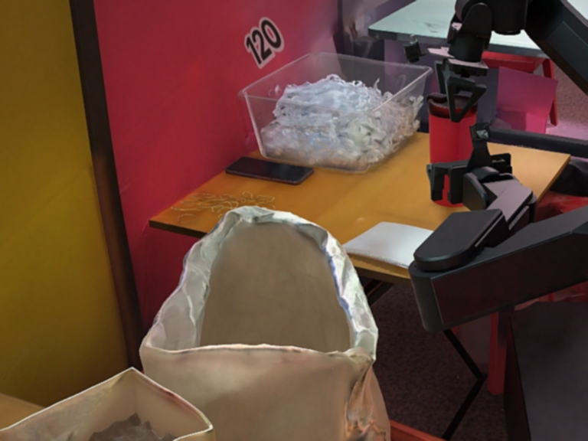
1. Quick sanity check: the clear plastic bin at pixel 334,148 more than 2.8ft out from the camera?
Yes
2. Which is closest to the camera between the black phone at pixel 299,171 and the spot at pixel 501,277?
The spot at pixel 501,277
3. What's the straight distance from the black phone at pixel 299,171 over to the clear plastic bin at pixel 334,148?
0.3ft
